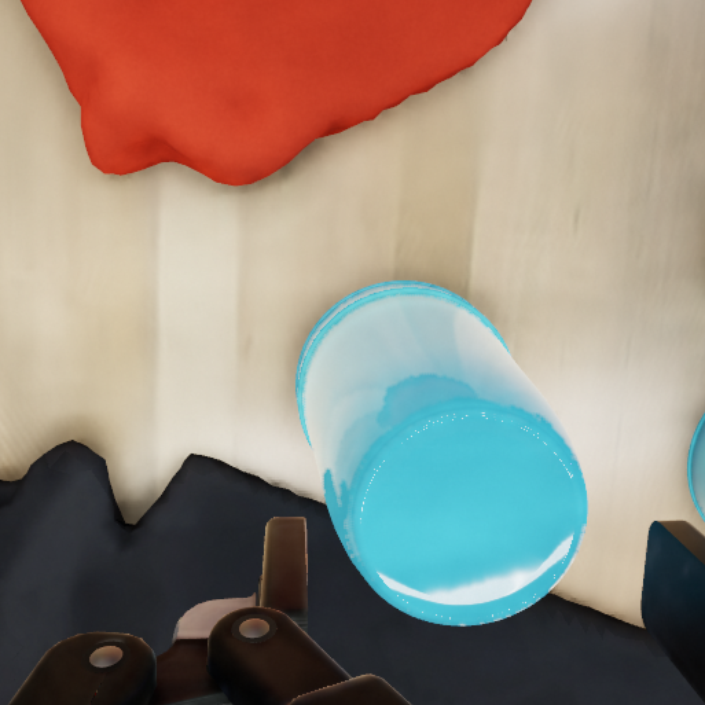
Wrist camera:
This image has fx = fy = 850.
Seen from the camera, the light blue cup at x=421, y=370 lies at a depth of 7.5 in.
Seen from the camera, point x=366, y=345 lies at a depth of 9.0 in.
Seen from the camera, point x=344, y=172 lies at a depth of 10.9 in.
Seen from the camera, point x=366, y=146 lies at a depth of 10.9 in.
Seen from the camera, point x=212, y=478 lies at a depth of 11.4 in.
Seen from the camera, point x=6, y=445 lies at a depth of 11.4 in.
